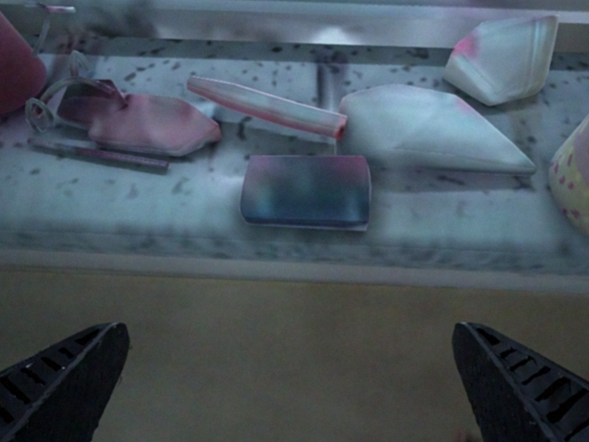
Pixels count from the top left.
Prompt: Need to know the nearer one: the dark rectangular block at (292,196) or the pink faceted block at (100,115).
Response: the dark rectangular block

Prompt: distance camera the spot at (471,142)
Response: ~5.9 inches

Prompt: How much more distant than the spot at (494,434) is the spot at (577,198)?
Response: ~2.9 inches

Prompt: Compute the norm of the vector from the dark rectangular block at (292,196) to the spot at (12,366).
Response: ~4.1 inches

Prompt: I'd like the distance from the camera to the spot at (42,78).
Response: ~7.6 inches

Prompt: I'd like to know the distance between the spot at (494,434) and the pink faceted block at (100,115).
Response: ~7.8 inches

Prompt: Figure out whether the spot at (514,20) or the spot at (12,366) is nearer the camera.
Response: the spot at (12,366)

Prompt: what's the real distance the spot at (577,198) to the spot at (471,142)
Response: ~1.9 inches

